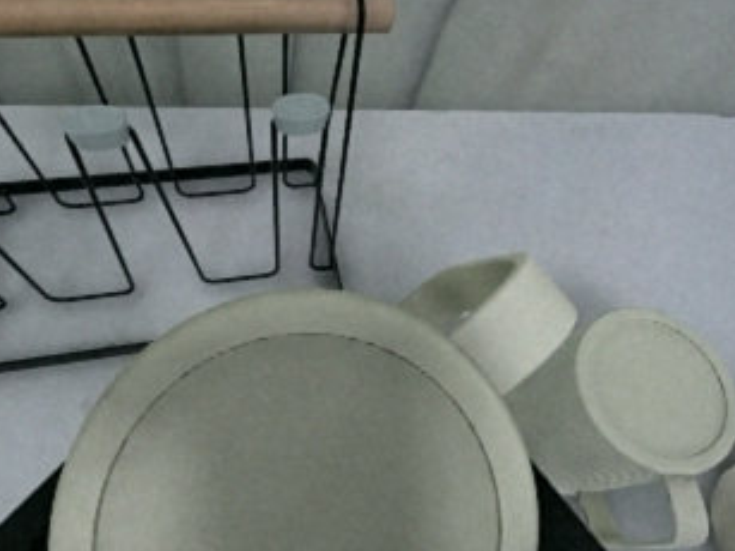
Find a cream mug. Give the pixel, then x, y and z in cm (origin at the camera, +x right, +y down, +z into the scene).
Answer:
(331, 537), at (-0.6, 4.4, 7.9)

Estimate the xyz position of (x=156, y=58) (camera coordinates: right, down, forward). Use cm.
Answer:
(-15.6, -15.4, 36.8)

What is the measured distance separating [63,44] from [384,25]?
265 mm

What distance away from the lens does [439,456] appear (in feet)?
0.271

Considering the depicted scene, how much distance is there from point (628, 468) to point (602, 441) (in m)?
0.018

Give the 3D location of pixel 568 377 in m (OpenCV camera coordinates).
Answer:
(0.095, 0.051, 0.240)

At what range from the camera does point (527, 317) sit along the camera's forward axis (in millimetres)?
86

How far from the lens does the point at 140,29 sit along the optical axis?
0.614ft

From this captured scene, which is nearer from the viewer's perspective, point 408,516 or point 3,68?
point 408,516

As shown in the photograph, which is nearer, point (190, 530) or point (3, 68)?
point (190, 530)

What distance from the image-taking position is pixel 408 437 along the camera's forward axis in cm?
8.2

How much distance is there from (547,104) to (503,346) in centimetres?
43.1

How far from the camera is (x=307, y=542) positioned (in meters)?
0.078

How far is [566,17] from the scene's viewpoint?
1.273ft

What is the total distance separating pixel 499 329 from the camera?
0.086 metres

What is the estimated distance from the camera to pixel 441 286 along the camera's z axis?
0.494 feet
